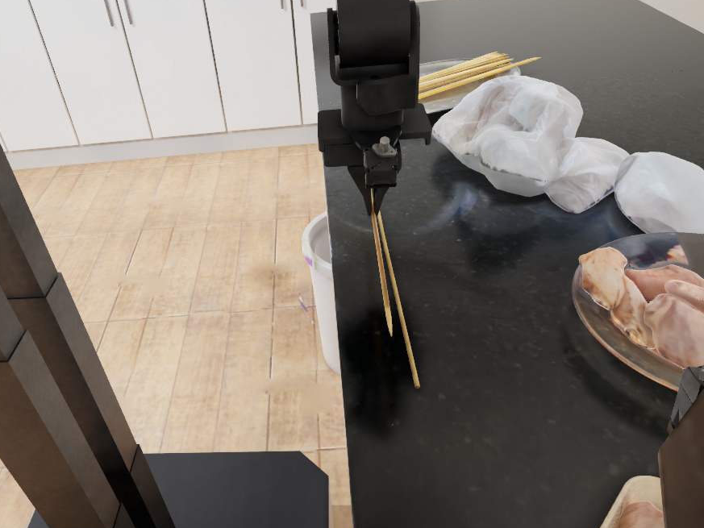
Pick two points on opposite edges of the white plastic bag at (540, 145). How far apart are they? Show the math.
Real size ≈ 22.8 cm
Opposite edges: (469, 93), (607, 194)
Size in pixels = sqrt((607 - 469)^2 + (194 - 93)^2) = 171 px
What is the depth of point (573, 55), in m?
1.083
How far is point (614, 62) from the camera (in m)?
1.036
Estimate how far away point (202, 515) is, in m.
1.137
